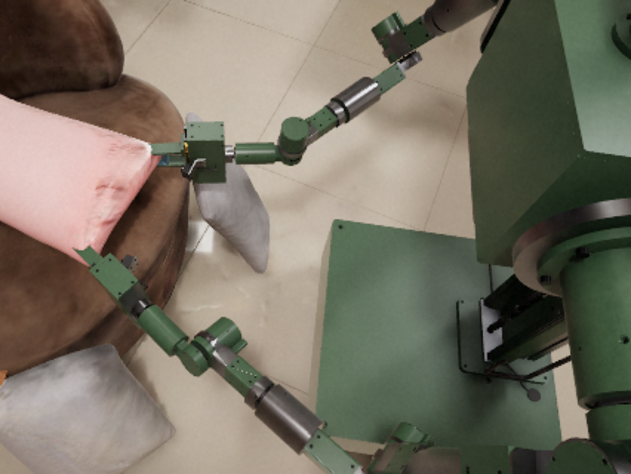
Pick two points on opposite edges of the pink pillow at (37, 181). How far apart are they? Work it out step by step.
Physical size ≈ 23.7 cm
Opposite edges: (19, 229), (63, 117)
Size in pixels = √((63 - 19)² + (229 - 117)²) = 120 px
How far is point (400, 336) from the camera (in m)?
1.134
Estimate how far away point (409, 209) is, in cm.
158.4
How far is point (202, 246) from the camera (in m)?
1.489
